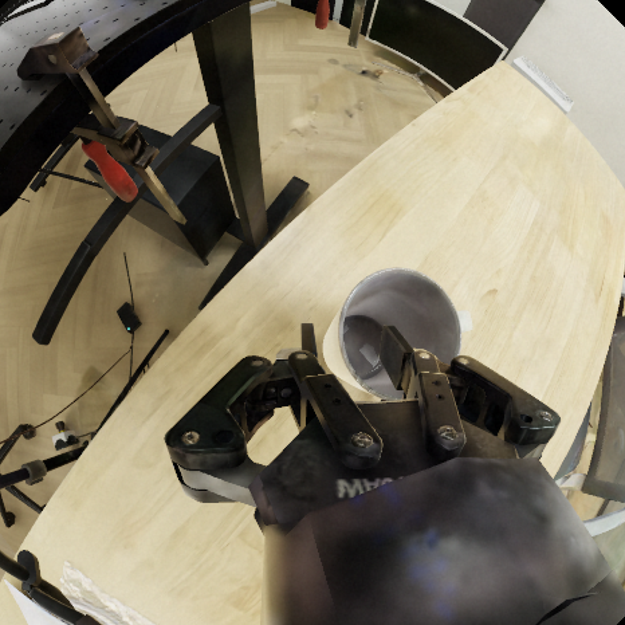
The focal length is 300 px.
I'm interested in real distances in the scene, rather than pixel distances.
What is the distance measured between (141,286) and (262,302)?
864 millimetres

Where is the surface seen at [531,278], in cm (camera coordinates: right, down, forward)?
(31.1, -5.1, 34.6)

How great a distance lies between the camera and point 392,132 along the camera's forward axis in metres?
1.199

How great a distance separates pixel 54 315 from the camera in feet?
0.926

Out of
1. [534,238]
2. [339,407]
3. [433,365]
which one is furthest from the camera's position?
[534,238]

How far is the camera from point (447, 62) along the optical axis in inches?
42.57

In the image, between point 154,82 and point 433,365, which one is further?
point 154,82

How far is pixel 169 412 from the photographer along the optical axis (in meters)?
0.270

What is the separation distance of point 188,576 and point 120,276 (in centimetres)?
101.9

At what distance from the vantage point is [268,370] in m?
0.116

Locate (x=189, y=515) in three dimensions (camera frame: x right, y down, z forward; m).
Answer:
(-0.129, 0.215, 0.249)

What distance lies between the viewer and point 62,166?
101.2 cm

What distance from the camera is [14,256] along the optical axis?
2.970 feet

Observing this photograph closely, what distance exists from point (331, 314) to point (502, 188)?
1.115 feet

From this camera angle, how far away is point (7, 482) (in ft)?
0.697

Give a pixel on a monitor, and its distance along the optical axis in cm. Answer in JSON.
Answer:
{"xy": [405, 32], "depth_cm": 106.9}

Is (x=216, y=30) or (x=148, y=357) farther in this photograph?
(x=148, y=357)

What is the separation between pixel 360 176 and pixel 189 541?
0.471 m
